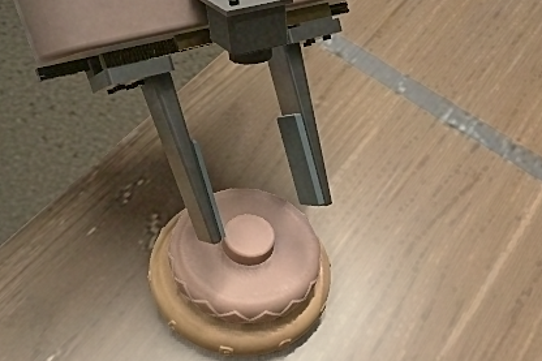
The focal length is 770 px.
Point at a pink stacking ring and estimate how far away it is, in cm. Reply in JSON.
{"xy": [285, 261], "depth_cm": 37.6}
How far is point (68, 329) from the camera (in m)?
0.37
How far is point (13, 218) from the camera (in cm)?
136.4
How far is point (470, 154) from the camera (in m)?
0.49
